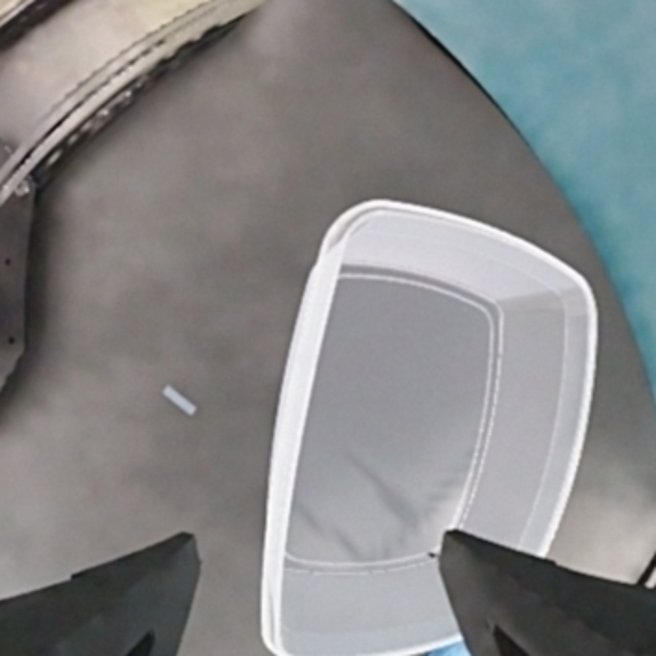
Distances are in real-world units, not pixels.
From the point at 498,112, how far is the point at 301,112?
162 mm

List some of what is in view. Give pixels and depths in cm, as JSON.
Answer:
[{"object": "clear plastic container", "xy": [491, 322], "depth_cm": 21.5}]

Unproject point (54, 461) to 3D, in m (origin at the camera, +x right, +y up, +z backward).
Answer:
(-0.152, -0.075, -0.149)

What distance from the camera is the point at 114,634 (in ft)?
0.10

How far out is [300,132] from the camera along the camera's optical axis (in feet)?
0.61

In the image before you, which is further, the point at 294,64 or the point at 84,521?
the point at 294,64

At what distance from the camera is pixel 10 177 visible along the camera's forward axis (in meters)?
0.12

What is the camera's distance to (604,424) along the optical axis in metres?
0.26

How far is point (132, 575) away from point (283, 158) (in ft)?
0.64

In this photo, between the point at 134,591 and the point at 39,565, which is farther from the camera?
the point at 39,565

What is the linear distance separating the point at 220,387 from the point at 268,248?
0.08 m

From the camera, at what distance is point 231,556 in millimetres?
174

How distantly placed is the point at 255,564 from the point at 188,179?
0.732 feet

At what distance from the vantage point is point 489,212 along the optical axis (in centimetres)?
21.8

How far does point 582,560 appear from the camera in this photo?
0.26 m

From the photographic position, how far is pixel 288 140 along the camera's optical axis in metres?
0.18

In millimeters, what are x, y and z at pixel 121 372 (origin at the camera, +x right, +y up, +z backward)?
(-105, -23, -161)

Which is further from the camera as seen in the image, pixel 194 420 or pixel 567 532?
pixel 567 532
